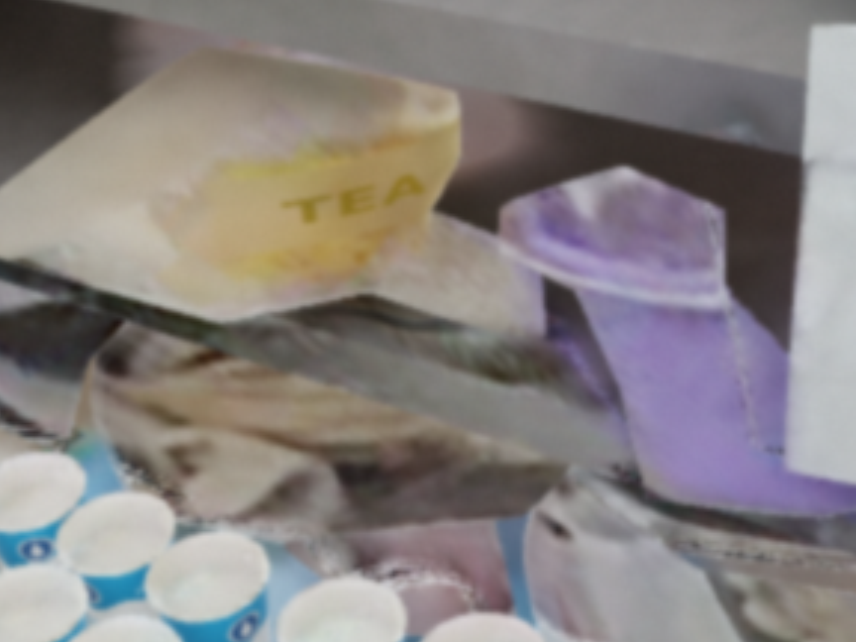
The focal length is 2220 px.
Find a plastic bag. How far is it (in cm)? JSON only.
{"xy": [301, 188], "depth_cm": 116.1}
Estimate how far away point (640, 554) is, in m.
1.179
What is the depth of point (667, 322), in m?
1.040
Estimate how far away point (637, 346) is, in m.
1.054
